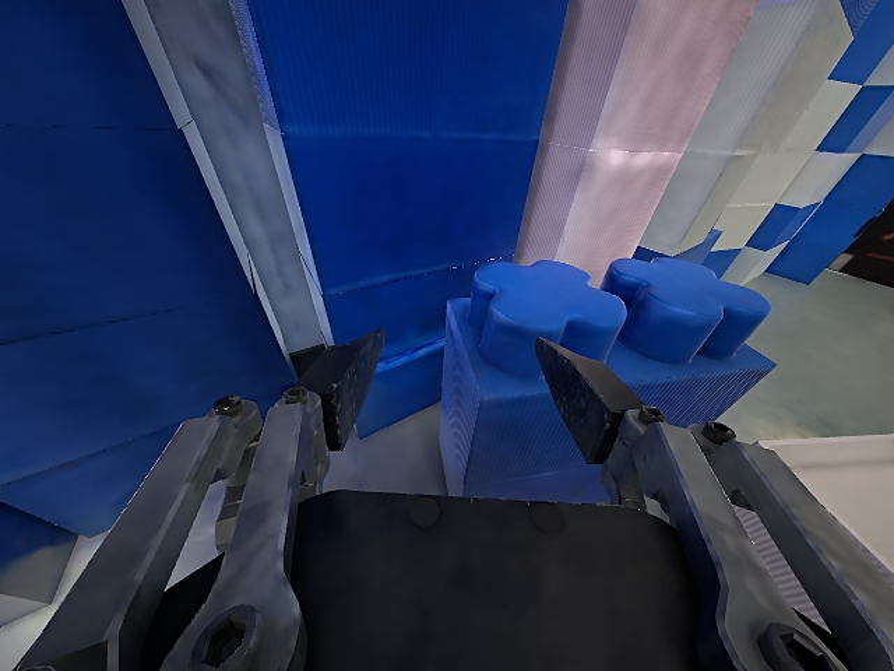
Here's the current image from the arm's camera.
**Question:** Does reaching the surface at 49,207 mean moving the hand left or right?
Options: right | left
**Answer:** left

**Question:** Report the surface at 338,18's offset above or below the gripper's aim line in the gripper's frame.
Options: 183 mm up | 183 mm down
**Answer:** 183 mm up

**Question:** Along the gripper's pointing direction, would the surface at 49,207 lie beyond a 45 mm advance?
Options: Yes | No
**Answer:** Yes

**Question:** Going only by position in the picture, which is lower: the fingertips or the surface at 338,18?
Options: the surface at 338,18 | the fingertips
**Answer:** the fingertips

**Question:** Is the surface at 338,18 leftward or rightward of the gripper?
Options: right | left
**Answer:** left

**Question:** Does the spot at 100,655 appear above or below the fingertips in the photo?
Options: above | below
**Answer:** below

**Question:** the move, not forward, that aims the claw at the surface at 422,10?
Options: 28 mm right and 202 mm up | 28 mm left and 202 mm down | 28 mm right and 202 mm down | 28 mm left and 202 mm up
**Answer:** 28 mm left and 202 mm up

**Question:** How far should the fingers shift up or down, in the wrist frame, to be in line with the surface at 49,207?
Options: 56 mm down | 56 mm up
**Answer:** 56 mm up

